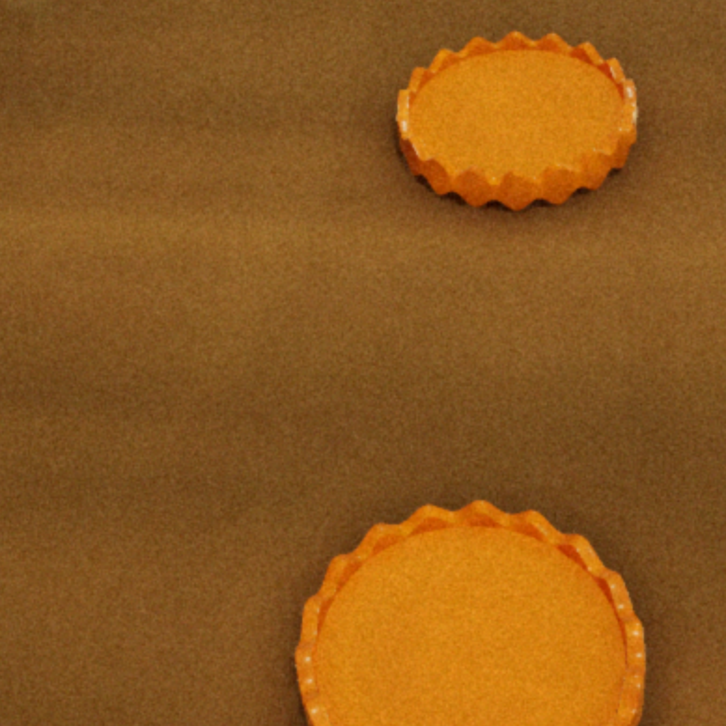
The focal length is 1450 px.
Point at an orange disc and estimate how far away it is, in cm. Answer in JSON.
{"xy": [497, 114], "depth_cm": 19.6}
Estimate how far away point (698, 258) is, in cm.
17.7
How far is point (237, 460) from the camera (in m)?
0.16
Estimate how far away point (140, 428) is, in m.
0.17
